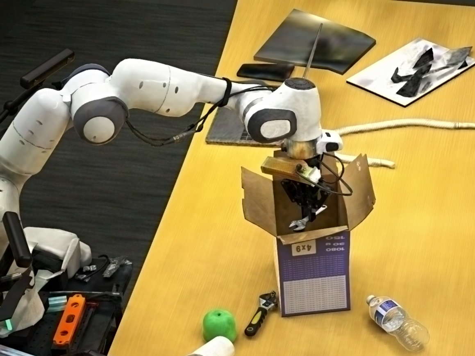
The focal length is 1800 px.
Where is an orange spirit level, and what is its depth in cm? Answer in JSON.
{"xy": [63, 336], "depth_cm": 420.7}
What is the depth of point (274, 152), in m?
4.31
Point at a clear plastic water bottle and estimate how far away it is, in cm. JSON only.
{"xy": [405, 329], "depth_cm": 410.5}
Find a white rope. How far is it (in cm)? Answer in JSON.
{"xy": [455, 125], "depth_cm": 493.1}
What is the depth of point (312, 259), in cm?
418.4
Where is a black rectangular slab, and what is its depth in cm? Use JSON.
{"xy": [269, 74], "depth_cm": 523.6}
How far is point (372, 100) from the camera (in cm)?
509.4
